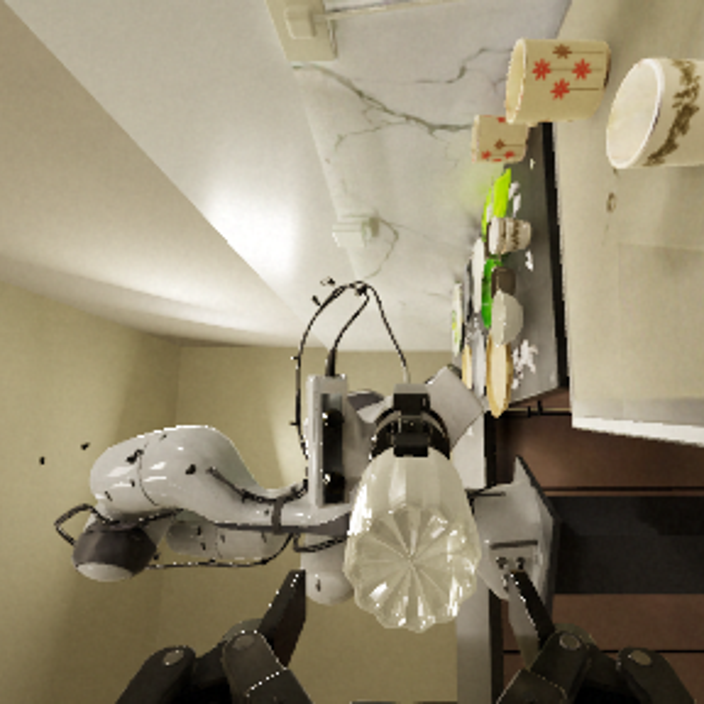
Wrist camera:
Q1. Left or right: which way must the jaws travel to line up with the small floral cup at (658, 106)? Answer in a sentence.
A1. Compared with the jaws, the small floral cup at (658, 106) is off to the right.

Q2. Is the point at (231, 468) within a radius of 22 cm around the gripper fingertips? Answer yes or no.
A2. No

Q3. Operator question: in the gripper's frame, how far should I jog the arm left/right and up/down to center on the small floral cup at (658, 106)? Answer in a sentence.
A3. The sideways and vertical offset from the gripper's axis to the small floral cup at (658, 106) is 15.9 cm right and 25.8 cm up.

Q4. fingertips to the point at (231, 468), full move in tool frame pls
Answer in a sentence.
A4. Measured from the fingertips in the tool frame, the point at (231, 468) lies 24.5 cm left, 6.0 cm down and 34.7 cm forward.

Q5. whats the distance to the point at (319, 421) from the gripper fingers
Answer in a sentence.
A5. Distance from the claw tips to the point at (319, 421) is estimated at 22.6 cm.

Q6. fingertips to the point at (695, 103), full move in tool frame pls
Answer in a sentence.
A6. Relative to the jaws and in their own frame, the point at (695, 103) is 18.2 cm right, 25.9 cm up and 6.9 cm forward.

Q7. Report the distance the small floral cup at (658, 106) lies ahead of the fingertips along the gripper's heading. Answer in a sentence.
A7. Ignoring sideways offset, the small floral cup at (658, 106) is ahead of the fingertips along the gripper's axis by 6.9 cm.

